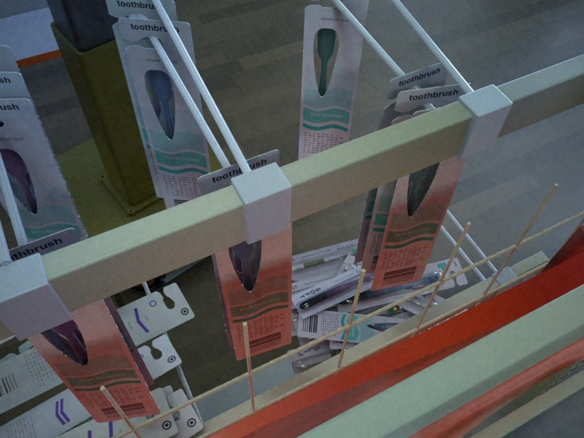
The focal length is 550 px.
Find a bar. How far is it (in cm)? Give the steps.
Pixel: (141, 262)
Endpoints: (51, 285), (243, 214)
Size in the image = √((243 − 51)² + (285 − 214)²) = 205 px
Physical size ≈ 9.7 cm
Distance from the camera = focal length × physical size ÷ size in the image = 550 × 9.7 ÷ 205 = 26.0 cm
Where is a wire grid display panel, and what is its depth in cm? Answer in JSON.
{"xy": [108, 394], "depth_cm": 22.6}
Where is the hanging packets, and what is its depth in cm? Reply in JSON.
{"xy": [426, 214], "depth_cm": 44.9}
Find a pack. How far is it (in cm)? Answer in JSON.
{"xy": [146, 319], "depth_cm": 63.8}
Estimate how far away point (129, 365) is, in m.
0.379
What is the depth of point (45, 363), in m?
0.592
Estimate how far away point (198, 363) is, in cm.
156.8
